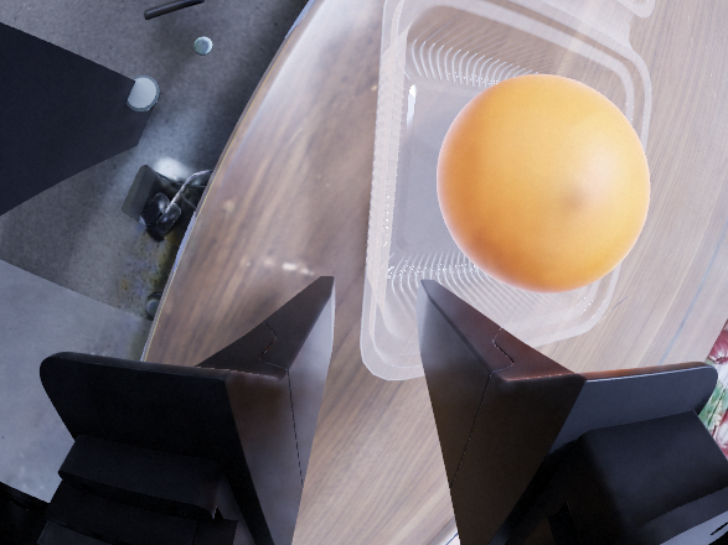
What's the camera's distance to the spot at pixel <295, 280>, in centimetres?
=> Looks like 14.9 centimetres.
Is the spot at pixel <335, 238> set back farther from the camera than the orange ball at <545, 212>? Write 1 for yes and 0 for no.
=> 1
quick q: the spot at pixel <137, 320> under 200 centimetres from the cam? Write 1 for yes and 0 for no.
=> 1
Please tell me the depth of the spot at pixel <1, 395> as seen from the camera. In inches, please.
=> About 17.8 inches.
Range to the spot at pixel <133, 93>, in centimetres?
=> That's 49.9 centimetres.
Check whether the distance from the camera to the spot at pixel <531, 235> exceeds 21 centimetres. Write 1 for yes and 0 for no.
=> 0
